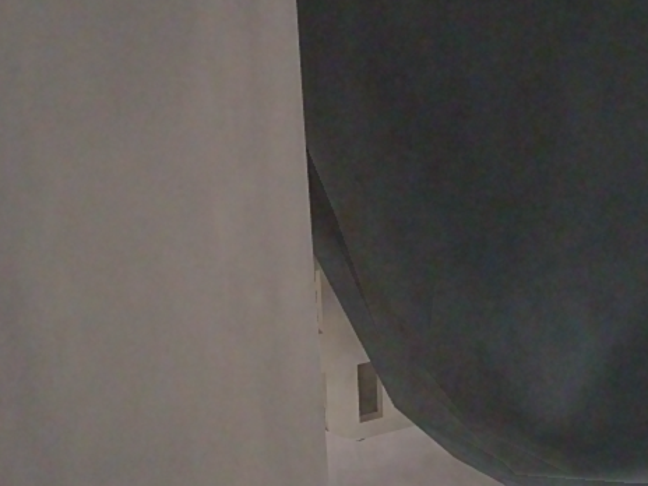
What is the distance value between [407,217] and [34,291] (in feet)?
0.05

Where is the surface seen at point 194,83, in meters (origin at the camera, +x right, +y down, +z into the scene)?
(-0.004, -0.004, 0.029)

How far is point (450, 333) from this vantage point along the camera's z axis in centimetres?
4.5

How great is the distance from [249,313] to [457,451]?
7.2cm

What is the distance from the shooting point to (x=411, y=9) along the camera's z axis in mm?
34

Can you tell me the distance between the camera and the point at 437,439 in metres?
0.10

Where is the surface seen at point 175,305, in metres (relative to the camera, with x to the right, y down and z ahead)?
(-0.004, 0.002, 0.031)

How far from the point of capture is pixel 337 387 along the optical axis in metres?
0.16

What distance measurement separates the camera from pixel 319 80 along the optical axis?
0.04 m

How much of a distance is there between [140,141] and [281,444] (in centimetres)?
1.1

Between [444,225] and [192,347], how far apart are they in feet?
0.04

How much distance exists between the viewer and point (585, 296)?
0.04 metres

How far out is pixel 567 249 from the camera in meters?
0.04

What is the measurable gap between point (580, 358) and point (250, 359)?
15mm

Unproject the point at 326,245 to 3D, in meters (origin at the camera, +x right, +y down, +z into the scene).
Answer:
(0.000, 0.000, 0.090)

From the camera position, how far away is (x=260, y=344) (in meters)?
0.03

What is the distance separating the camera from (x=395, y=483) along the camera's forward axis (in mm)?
164
